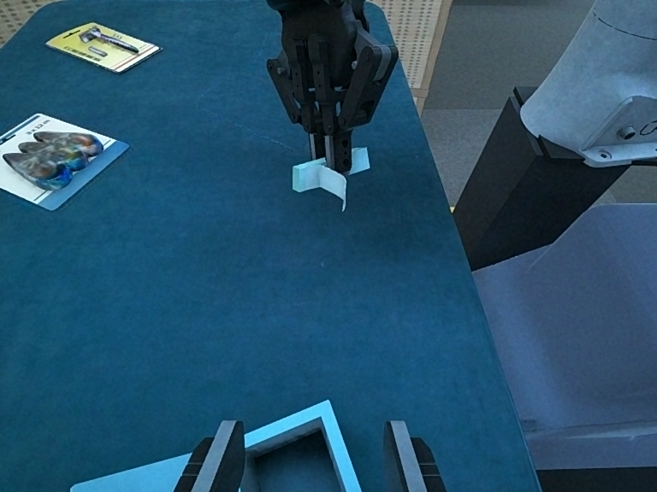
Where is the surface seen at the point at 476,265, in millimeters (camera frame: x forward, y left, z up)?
(711, -311, -40)

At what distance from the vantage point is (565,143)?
461mm

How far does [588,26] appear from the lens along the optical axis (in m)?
0.398

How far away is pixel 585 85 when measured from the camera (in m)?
0.417

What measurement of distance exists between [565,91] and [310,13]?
0.377m

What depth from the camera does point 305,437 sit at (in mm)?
266

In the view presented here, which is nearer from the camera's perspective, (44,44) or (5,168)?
(5,168)

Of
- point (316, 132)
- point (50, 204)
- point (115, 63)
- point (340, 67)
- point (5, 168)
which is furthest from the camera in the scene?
point (115, 63)

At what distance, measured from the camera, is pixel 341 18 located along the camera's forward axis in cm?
22.1

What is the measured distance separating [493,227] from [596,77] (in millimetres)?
262

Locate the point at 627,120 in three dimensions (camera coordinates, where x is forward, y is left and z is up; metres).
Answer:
(0.423, -0.373, 0.157)

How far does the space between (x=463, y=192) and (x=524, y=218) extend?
16.6 cm

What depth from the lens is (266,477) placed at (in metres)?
0.251

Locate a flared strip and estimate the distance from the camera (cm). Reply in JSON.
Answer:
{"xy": [299, 179], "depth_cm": 27.6}

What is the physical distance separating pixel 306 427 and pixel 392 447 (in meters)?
0.134

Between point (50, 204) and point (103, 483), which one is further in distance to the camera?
point (50, 204)

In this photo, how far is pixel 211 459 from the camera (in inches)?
4.12

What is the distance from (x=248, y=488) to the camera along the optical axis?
208 mm
